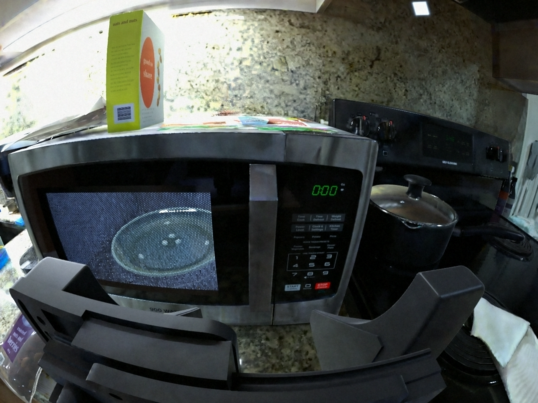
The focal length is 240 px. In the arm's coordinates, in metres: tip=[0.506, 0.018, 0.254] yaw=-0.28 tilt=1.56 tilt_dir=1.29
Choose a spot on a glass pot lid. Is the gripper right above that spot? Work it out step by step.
Glass pot lid: pixel (435, 213)
Going straight down, the gripper lands at: (256, 401)
Gap right in the image ≈ 0.312 m
Gap up in the image ≈ 0.207 m
Image right, in the arm's axes = (cos(yaw), sin(yaw)) = (cos(-0.28), sin(-0.28)) = (0.961, -0.276)
Image up, in the arm's axes = (-sin(yaw), cos(yaw)) = (0.276, 0.961)
Move = gap right * image right + gap up * image up = 0.312 * (0.961, -0.276) + 0.207 * (0.276, 0.961) = (0.357, 0.113) m
Target = tip + move = (0.506, 0.018) + (0.357, 0.113) = (0.863, 0.131) m
Length of the move = sqrt(0.357^2 + 0.113^2) = 0.374 m
Lined up (within 0.02 m)? 0.374 >= 0.02, so no
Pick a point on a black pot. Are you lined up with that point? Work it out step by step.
Black pot: pixel (406, 251)
Going straight down, the gripper lands at: (256, 401)
Gap right in the image ≈ 0.252 m
Gap up in the image ≈ 0.185 m
Image right, in the arm's axes = (cos(yaw), sin(yaw)) = (cos(-0.28), sin(-0.28)) = (0.961, -0.276)
Image up, in the arm's axes = (-sin(yaw), cos(yaw)) = (0.276, 0.961)
Move = gap right * image right + gap up * image up = 0.252 * (0.961, -0.276) + 0.185 * (0.276, 0.961) = (0.293, 0.108) m
Target = tip + move = (0.506, 0.018) + (0.293, 0.108) = (0.799, 0.126) m
Length of the move = sqrt(0.293^2 + 0.108^2) = 0.312 m
Lined up (within 0.02 m)? 0.312 >= 0.02, so no
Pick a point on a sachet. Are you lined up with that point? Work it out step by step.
Sachet: pixel (191, 123)
Going straight down, the gripper lands at: (256, 401)
Gap right in the image ≈ -0.090 m
Gap up in the image ≈ 0.191 m
Image right, in the arm's axes = (cos(yaw), sin(yaw)) = (cos(-0.28), sin(-0.28)) = (0.961, -0.276)
Image up, in the arm's axes = (-sin(yaw), cos(yaw)) = (0.276, 0.961)
Move = gap right * image right + gap up * image up = -0.090 * (0.961, -0.276) + 0.191 * (0.276, 0.961) = (-0.034, 0.208) m
Target = tip + move = (0.506, 0.018) + (-0.034, 0.208) = (0.472, 0.226) m
Length of the move = sqrt((-0.034)^2 + 0.208^2) = 0.211 m
Lined up (within 0.02 m)? 0.211 >= 0.02, so no
